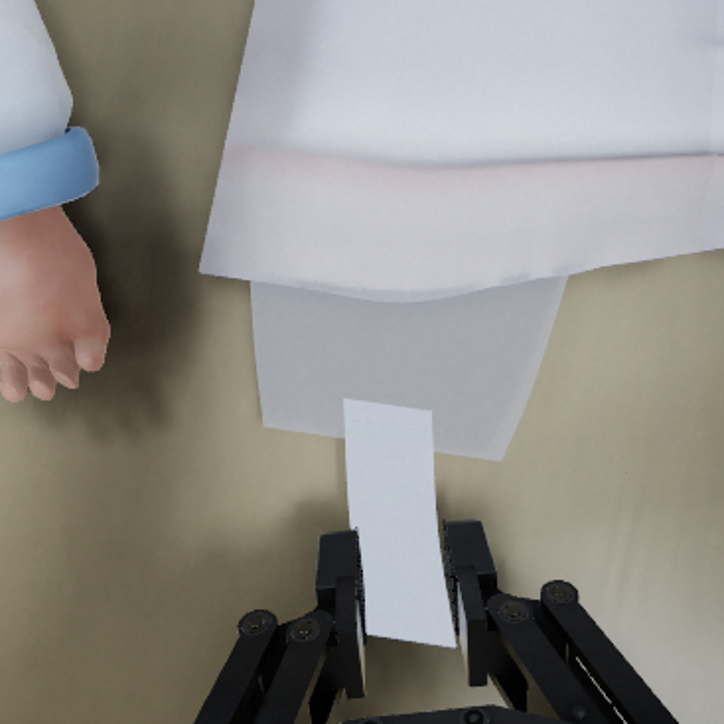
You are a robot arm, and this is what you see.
Tell me the distance from the camera to the spot at (206, 77). (Unit: cm)

~21.0cm

In this picture, how far from the camera is the spot at (450, 141)? (Unit: cm)

~19.9cm

Which is nearer in depth, the spot at (8, 152) or the spot at (310, 210)?

The spot at (8, 152)

Estimate how far the spot at (206, 77) lies from the spot at (699, 150) in the physical scene. (Unit: cm)

~13.8cm

Depth to the spot at (699, 150), please. (Unit: cm)

~19.8cm

Camera distance of the spot at (77, 68)? (Unit: cm)

~21.1cm

Does the spot at (715, 135) fall at a range of less than 16cm from the camera? True or false?

False

